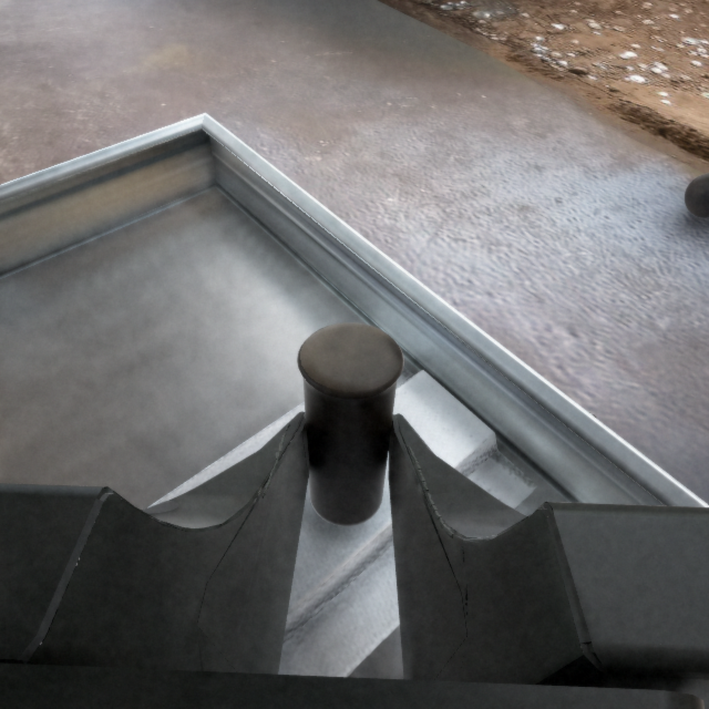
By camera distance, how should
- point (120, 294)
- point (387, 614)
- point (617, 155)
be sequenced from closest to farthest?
point (387, 614) → point (120, 294) → point (617, 155)

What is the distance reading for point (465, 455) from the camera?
188 millimetres

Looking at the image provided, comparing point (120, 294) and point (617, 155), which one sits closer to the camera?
point (120, 294)

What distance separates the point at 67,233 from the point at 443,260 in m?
0.191

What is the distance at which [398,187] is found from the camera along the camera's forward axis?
30.6 centimetres

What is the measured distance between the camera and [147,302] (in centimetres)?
24.2

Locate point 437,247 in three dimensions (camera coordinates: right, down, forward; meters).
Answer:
(0.044, -0.057, 0.275)

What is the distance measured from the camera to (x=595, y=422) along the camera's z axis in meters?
0.164

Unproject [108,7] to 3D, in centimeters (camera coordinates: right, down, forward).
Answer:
(-21.7, -30.5, 45.6)

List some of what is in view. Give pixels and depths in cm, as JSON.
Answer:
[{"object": "dark cylinder", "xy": [342, 356], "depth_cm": 12.4}]

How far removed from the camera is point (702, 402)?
21.9 cm

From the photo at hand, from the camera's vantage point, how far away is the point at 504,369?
178 mm

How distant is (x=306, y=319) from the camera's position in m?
0.239

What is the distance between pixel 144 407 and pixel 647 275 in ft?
0.821

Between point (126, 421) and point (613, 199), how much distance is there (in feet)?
0.945

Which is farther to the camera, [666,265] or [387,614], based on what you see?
[666,265]

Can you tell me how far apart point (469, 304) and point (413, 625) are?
0.175 meters

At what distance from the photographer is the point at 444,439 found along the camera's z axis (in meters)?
0.192
